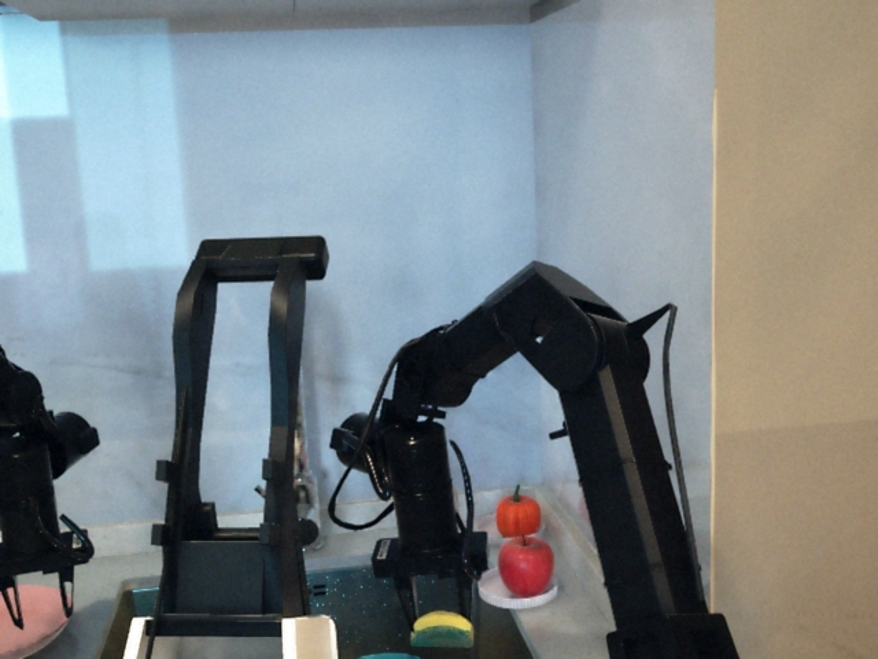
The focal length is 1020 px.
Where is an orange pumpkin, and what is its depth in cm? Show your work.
Pixel: (519, 508)
Opposite edges: (500, 499), (534, 534)
Span in pixels = sqrt((534 - 500)^2 + (534 - 499)^2) = 49 px
Real span: about 6.8 cm
Distance = focal length * real span / span in pixels = 1020 * 6.8 / 49 = 141.6 cm
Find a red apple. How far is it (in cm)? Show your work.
Pixel: (530, 564)
Opposite edges: (526, 535), (526, 597)
Span in pixels = 597 - 535 = 62 px
Real span: about 7.6 cm
Distance = focal length * real span / span in pixels = 1020 * 7.6 / 62 = 125.0 cm
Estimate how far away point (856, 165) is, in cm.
88.4
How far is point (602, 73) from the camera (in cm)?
113.4
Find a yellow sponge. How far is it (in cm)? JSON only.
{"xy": [447, 623], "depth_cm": 95.3}
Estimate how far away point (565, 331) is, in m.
0.79
